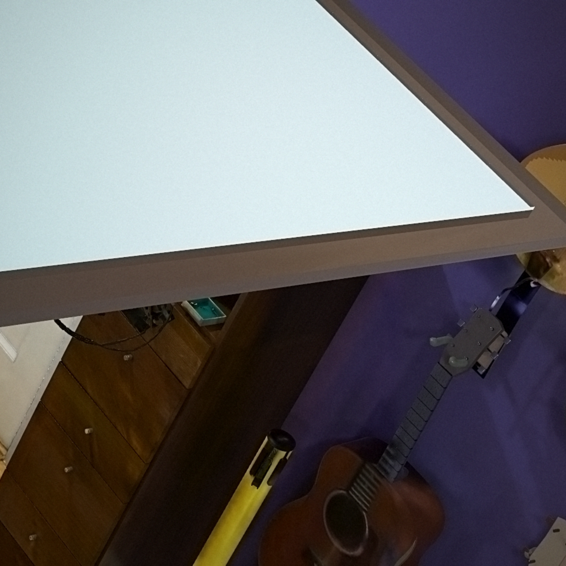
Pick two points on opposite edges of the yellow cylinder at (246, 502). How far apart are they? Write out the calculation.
True size: about 6.4 cm
Edges: (232, 494), (258, 509)
Size in pixels = sqrt((258 - 232)^2 + (509 - 494)^2) = 30 px
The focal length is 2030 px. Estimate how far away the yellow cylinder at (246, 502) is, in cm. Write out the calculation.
Distance from the camera = focal length * true size / size in pixels = 2030 * 6.4 / 30 = 433.1 cm
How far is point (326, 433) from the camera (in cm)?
470.0
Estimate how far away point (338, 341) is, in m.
4.648
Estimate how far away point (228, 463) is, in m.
4.733
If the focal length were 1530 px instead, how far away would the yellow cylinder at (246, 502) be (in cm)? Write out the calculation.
Distance from the camera = focal length * true size / size in pixels = 1530 * 6.4 / 30 = 326.4 cm
